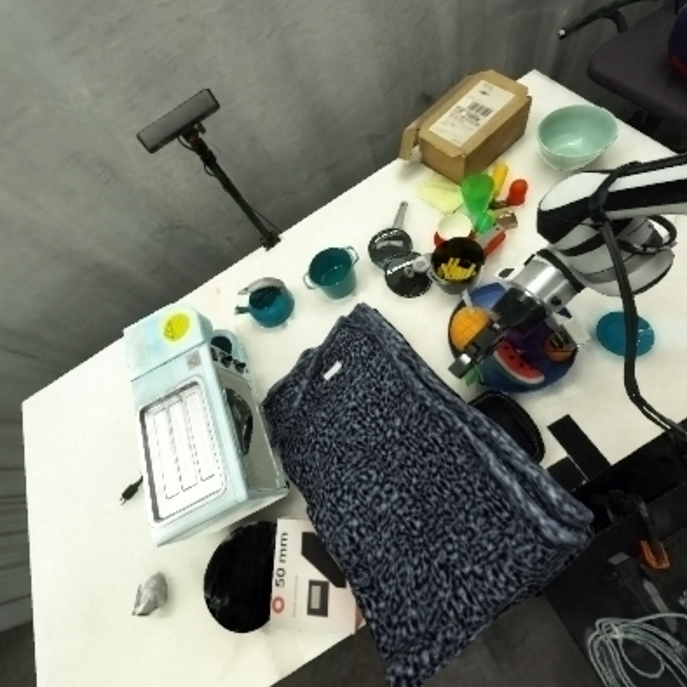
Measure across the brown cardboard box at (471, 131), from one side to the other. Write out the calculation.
True size: about 22.3 cm
Opposite edges: (441, 97), (496, 160)
Apparent size = sqrt((496 - 441)^2 + (160 - 97)^2) = 84 px
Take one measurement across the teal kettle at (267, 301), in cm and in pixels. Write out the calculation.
True size: about 14.3 cm
Opposite edges: (241, 290), (292, 312)
Apparent size = sqrt((292 - 241)^2 + (312 - 290)^2) = 56 px
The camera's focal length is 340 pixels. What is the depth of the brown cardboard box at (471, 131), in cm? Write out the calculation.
Depth = focal length * true size / apparent size = 340 * 22.3 / 84 = 90.3 cm
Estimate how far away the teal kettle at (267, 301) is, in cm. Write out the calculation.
Depth = focal length * true size / apparent size = 340 * 14.3 / 56 = 86.8 cm
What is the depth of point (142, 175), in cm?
93.4
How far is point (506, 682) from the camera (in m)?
1.102
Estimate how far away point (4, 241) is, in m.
0.899
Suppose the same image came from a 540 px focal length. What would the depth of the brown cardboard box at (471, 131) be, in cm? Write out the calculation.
Depth = focal length * true size / apparent size = 540 * 22.3 / 84 = 143.4 cm
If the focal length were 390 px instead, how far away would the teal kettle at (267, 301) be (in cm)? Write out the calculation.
Depth = focal length * true size / apparent size = 390 * 14.3 / 56 = 99.6 cm
